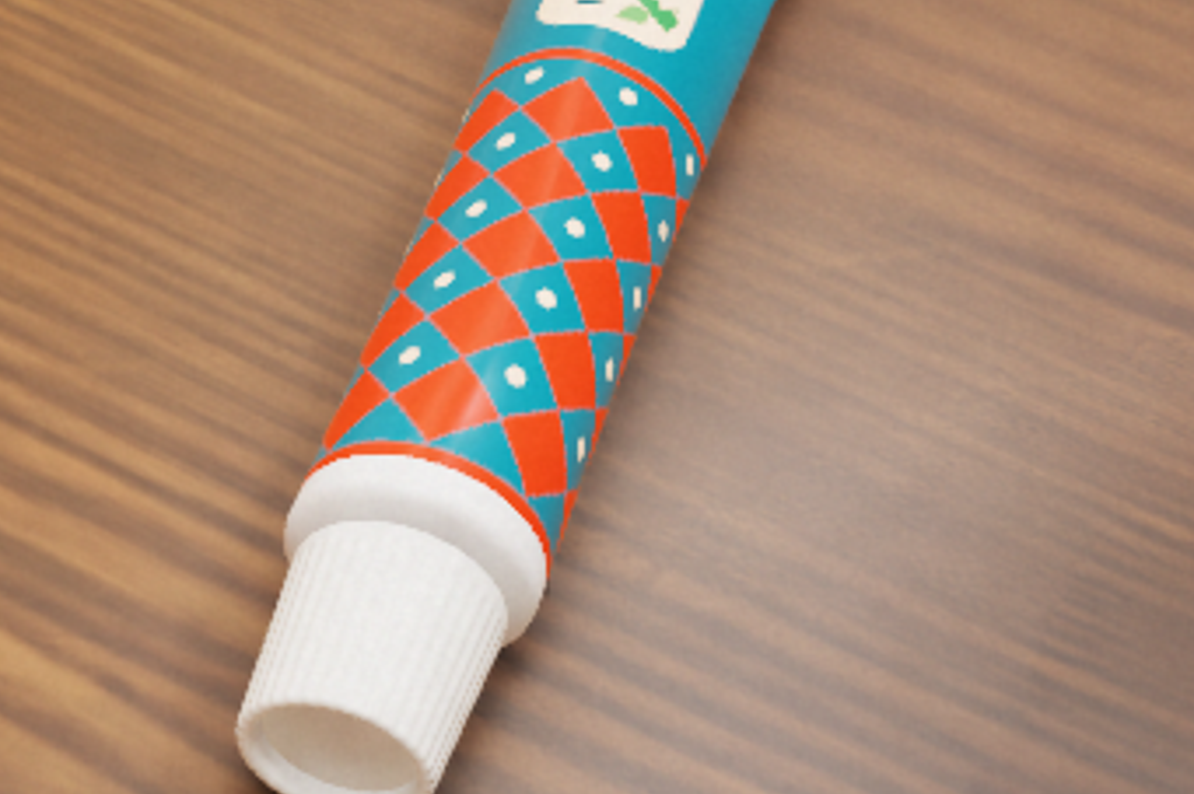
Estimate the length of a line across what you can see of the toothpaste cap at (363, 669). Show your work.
True span ≈ 1.7 cm
Edge pixels: (266, 636), (472, 707)
Span in the image = √((472 − 266)² + (707 − 636)²) = 218 px
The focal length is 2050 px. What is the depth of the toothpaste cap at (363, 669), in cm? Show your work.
Distance = focal length × true span / span in the image = 2050 × 1.7 / 218 = 16.0 cm
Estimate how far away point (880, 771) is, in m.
0.17
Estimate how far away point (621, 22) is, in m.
0.20
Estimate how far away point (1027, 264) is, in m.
0.22
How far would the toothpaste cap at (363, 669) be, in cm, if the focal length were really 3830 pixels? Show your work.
Distance = focal length × true span / span in the image = 3830 × 1.7 / 218 = 29.9 cm
